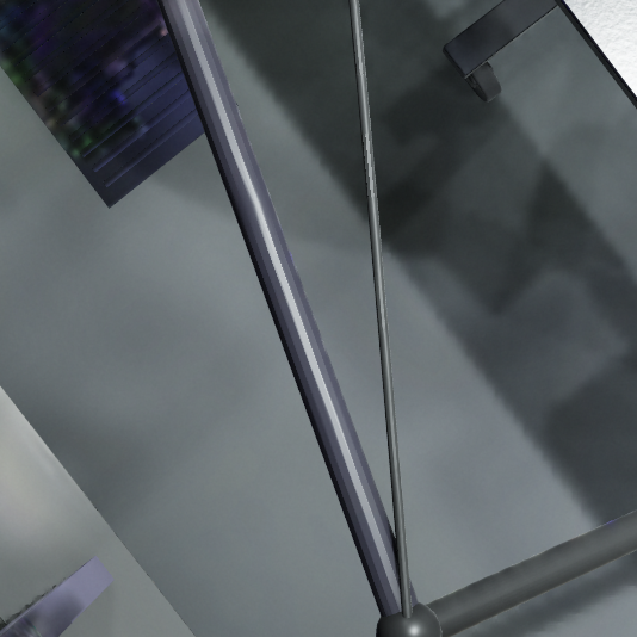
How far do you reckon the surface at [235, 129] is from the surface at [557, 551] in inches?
Looks like 12.6 inches.
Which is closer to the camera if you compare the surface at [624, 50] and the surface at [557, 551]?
That would be the surface at [557, 551].
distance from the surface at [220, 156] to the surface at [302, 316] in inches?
Around 4.1 inches.
